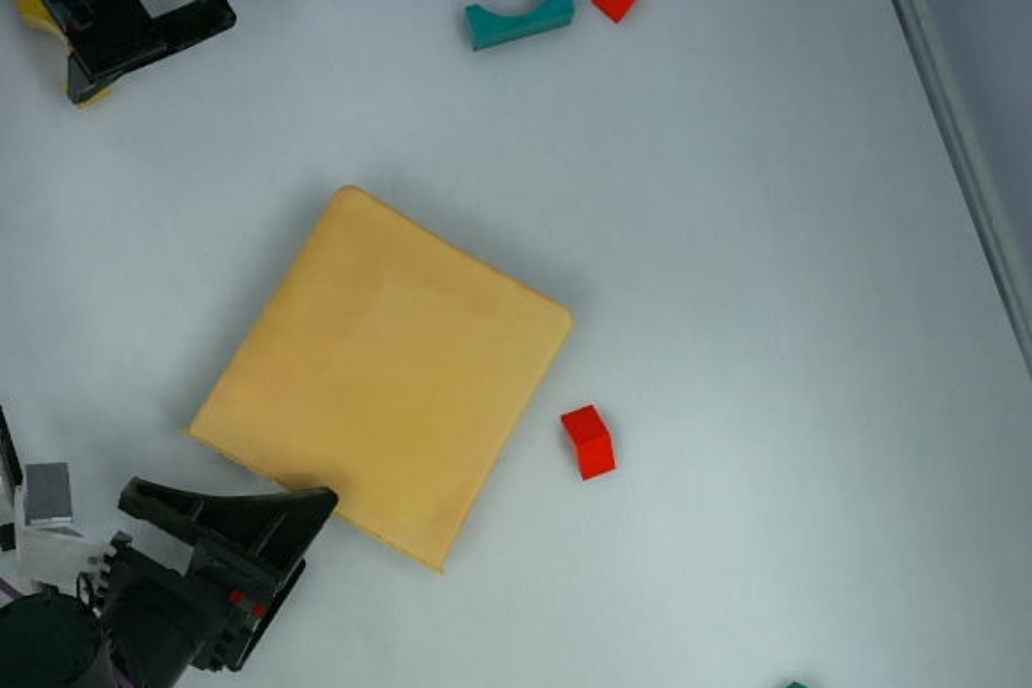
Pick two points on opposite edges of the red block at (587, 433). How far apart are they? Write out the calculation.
Real size ≈ 4.9 cm
Endpoints: (578, 409), (602, 474)
Size in the image = √((602 - 578)² + (474 - 409)²) = 69 px
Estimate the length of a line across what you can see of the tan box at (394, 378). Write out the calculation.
Real size ≈ 17.6 cm
Endpoints: (264, 307), (507, 440)
Size in the image = √((507 - 264)² + (440 - 307)²) = 277 px
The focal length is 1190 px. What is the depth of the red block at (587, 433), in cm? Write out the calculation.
Distance from the camera = focal length × real size / size in the image = 1190 × 4.9 / 69 = 84.5 cm
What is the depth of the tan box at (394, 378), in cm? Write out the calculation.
Distance from the camera = focal length × real size / size in the image = 1190 × 17.6 / 277 = 75.6 cm
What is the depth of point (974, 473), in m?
0.88
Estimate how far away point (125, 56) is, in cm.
71.0
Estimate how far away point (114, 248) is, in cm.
80.9
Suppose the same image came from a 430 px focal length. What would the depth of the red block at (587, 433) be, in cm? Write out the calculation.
Distance from the camera = focal length × real size / size in the image = 430 × 4.9 / 69 = 30.5 cm
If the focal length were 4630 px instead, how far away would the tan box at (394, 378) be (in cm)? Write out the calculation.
Distance from the camera = focal length × real size / size in the image = 4630 × 17.6 / 277 = 294.2 cm
